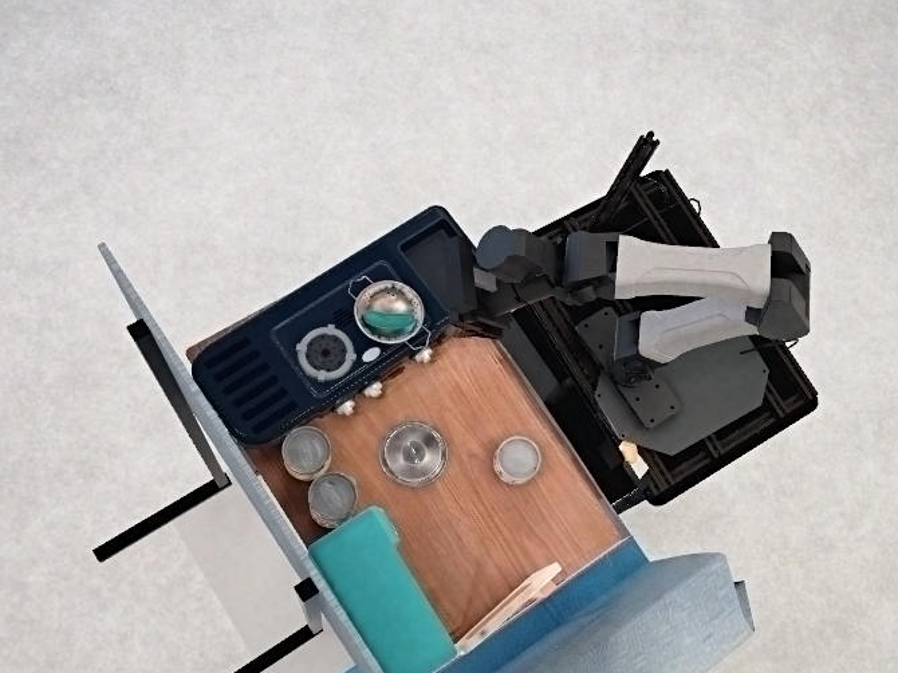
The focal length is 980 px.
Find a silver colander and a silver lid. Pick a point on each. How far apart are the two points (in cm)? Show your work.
Silver colander: pixel (383, 335), depth ~ 141.3 cm
Silver lid: pixel (408, 459), depth ~ 143.4 cm
Gap across the image ~ 18.2 cm
Depth gap = 143.4 - 141.3 = 2.1 cm
Straight-line distance = sqrt(gap across the image**2 + depth gap**2) = sqrt(18.2**2 + 2.1**2) = 18.3 cm
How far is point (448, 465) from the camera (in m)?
1.447
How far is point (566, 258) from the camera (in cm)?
119.2
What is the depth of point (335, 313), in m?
1.436
